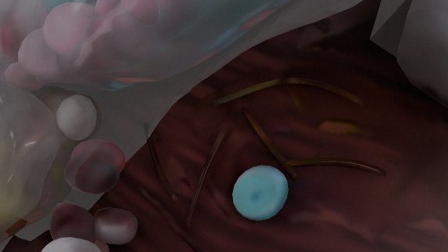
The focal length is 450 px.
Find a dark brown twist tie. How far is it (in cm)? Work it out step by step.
Location: (151, 151)
Opposite edges: (148, 138), (174, 203)
Size in pixels = √((174 − 148)² + (203 − 138)²) = 70 px
Real size ≈ 3.8 cm
Distance from the camera = focal length × real size / size in pixels = 450 × 3.8 / 70 = 24.4 cm
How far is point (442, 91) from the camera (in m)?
0.217
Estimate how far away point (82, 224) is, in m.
0.213
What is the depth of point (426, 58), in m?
0.207
